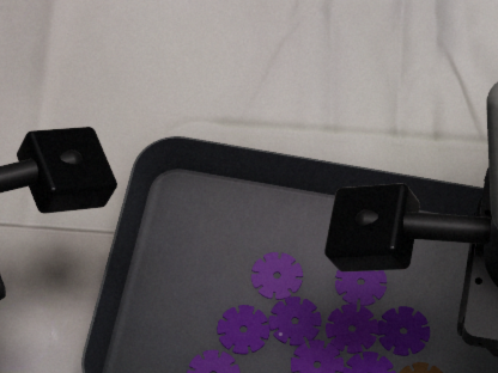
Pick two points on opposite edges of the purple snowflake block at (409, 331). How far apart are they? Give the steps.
Real span ≈ 3.2 cm
Endpoints: (378, 331), (429, 331)
Apparent span = 429 − 378 = 51 px
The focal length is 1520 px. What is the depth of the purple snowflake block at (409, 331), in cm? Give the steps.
Depth = focal length × real span ÷ apparent span = 1520 × 3.2 ÷ 51 = 95.4 cm
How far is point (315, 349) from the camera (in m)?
0.936
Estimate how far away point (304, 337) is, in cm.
94.1
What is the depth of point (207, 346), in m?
0.941
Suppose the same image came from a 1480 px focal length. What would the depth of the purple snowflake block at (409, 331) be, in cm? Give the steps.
Depth = focal length × real span ÷ apparent span = 1480 × 3.2 ÷ 51 = 92.9 cm
